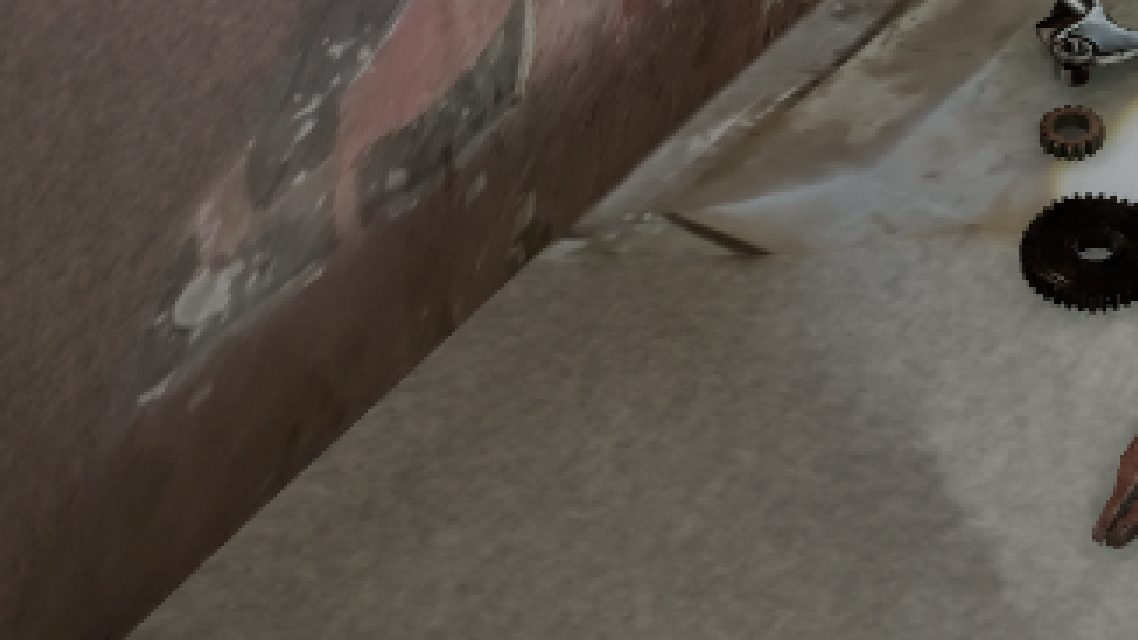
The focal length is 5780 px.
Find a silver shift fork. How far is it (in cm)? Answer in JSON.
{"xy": [1087, 29], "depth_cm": 299.7}
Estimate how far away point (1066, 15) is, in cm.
300.5
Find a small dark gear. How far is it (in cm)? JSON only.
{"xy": [1090, 141], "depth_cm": 294.7}
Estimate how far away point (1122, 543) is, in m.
2.76
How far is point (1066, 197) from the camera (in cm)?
291.3
